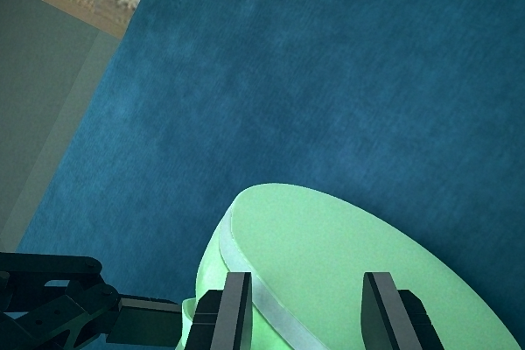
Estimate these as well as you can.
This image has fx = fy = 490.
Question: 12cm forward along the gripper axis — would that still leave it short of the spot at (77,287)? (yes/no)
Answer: no

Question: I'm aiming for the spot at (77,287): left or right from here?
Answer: I'd say left.

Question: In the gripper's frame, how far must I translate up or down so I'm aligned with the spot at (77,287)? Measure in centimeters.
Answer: Shift 4cm down.

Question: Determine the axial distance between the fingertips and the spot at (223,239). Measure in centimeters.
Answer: Still 5cm.

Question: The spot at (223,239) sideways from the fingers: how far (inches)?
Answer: 1in to the left, more or less.

